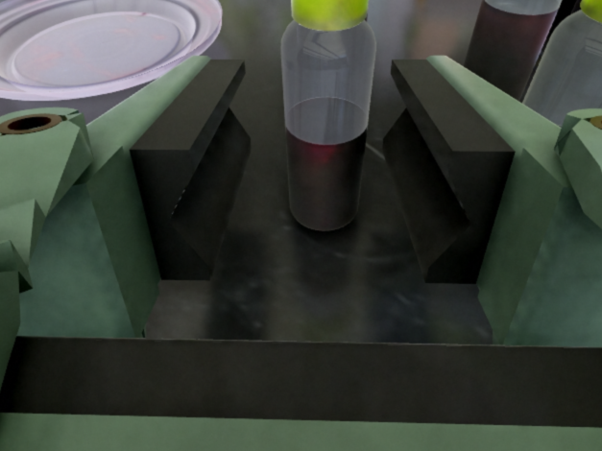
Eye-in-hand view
Distance (the vial near (330, 34), pixel (413, 192)):
3.1 cm
depth reading for pixel (474, 11):
19.3 cm
depth reading for the vial near (330, 34):
7.2 cm
